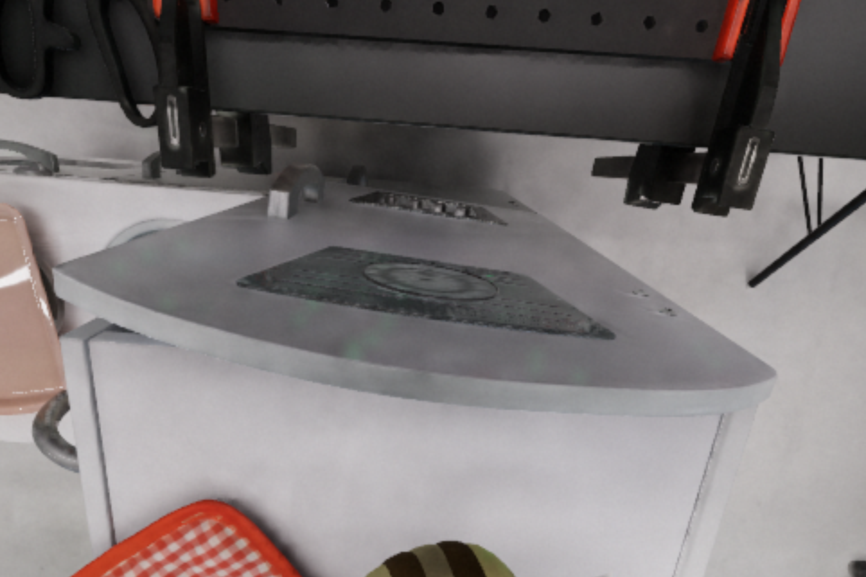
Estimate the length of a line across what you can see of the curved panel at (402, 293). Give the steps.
True size ~ 25.6 cm
Edges: (143, 237), (777, 374)
Size in pixels = sqrt((777 - 143)**2 + (374 - 237)**2) = 649 px
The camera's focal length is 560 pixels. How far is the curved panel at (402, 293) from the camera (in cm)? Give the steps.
Depth = focal length * true size / size in pixels = 560 * 25.6 / 649 = 22.1 cm
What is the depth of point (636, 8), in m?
0.27
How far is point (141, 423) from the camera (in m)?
0.22
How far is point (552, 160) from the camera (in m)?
0.95
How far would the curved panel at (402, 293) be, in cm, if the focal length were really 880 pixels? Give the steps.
Depth = focal length * true size / size in pixels = 880 * 25.6 / 649 = 34.7 cm
